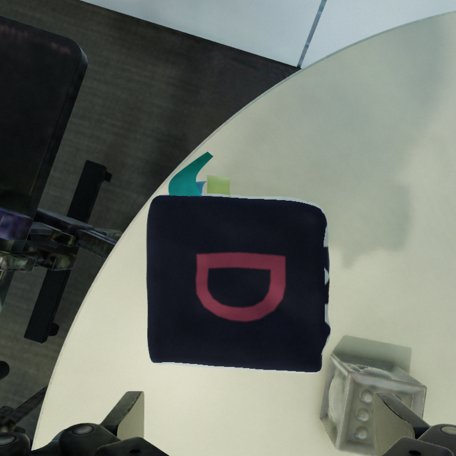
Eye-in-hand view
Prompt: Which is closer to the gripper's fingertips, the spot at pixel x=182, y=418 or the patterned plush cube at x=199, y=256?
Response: The patterned plush cube at x=199, y=256

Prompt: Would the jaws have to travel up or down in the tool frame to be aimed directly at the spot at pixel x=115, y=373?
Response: Down

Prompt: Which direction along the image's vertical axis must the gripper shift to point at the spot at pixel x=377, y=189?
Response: Up

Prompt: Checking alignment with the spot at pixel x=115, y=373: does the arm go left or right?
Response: Left

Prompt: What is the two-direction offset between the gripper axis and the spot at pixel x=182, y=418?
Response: Left 5.0 cm; down 6.9 cm

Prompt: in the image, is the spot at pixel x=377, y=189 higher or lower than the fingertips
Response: Higher

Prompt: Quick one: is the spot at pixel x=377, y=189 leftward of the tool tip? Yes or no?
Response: No

